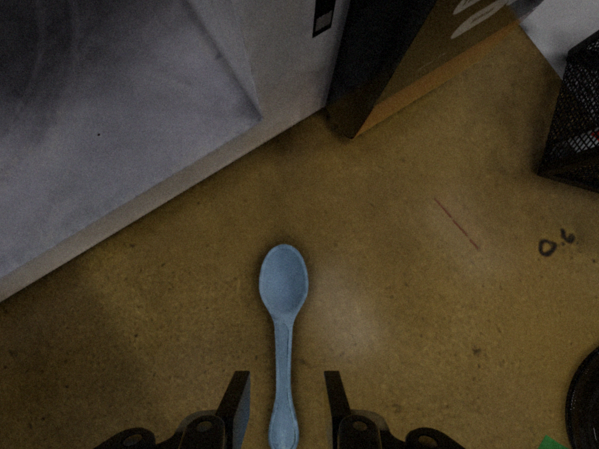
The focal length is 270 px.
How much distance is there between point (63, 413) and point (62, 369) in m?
0.029

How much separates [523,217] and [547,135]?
0.067 meters

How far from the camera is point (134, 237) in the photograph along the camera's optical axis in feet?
0.644

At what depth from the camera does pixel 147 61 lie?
15.1 centimetres

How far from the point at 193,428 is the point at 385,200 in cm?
17.4

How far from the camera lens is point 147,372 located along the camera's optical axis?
0.626 feet

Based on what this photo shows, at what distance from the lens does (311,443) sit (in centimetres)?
19.1

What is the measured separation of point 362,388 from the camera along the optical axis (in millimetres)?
194

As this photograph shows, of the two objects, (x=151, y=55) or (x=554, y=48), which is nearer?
(x=151, y=55)

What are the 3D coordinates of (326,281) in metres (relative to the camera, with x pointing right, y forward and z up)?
(0.020, 0.198, -0.042)

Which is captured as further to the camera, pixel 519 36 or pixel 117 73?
pixel 519 36

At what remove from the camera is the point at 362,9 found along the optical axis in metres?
0.100

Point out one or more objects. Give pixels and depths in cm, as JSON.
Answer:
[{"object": "black mesh basket", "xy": [598, 151], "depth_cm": 16.3}]

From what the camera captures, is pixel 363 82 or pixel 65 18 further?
pixel 65 18

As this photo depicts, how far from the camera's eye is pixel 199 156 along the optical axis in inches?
5.84

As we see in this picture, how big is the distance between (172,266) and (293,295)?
9.0 centimetres

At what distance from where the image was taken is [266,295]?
0.189 meters

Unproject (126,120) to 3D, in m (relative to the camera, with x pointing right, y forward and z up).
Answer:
(-0.096, 0.149, 0.057)
